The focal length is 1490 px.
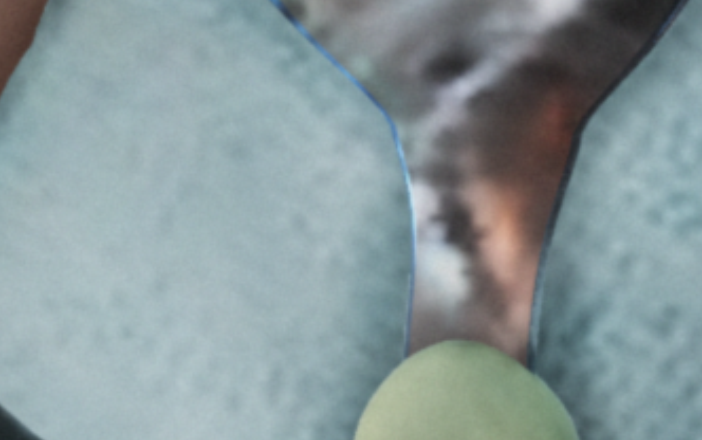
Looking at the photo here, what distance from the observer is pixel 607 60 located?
8.6 cm

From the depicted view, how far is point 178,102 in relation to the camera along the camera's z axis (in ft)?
0.32

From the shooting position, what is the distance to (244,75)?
0.10 m

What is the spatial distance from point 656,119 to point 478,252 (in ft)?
0.04

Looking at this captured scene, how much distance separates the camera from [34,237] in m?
0.10

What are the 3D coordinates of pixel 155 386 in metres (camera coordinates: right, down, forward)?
(-0.014, 0.012, 0.106)

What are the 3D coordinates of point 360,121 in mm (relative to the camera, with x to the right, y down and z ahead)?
(1, -6, 96)

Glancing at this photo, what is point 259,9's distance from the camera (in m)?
0.09

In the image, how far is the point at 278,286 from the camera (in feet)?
0.33

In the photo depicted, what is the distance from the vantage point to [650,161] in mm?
92

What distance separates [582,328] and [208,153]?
0.03 meters

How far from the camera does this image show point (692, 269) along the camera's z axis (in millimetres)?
93

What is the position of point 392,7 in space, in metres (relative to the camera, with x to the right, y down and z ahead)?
(0.002, -0.013, 0.089)

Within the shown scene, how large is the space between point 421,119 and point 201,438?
30 millimetres

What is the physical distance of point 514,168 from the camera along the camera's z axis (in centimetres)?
9.2
